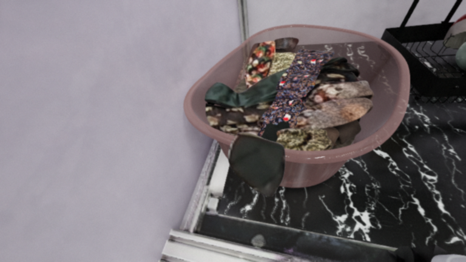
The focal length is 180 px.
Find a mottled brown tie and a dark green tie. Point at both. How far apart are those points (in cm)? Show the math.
Mottled brown tie: pixel (334, 112), depth ≈ 30.8 cm
Dark green tie: pixel (260, 88), depth ≈ 39.9 cm
Difference in the image plane ≈ 13.1 cm
Depth difference = 39.9 - 30.8 = 9.1 cm
Distance = sqrt(difference in the image plane^2 + depth difference^2) = sqrt(13.1^2 + 9.1^2) = 16.0 cm
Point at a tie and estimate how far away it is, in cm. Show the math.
Pixel: (262, 165)
Edges: (228, 153), (283, 174)
Apparent size = sqrt((283 - 228)^2 + (174 - 153)^2) = 59 px
Real size ≈ 7.3 cm
Depth = focal length * real size / apparent size = 180 * 7.3 / 59 = 22.3 cm
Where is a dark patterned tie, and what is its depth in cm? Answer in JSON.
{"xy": [287, 107], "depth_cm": 32.6}
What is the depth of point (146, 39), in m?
0.242
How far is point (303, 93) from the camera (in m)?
0.343
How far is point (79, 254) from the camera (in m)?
0.177
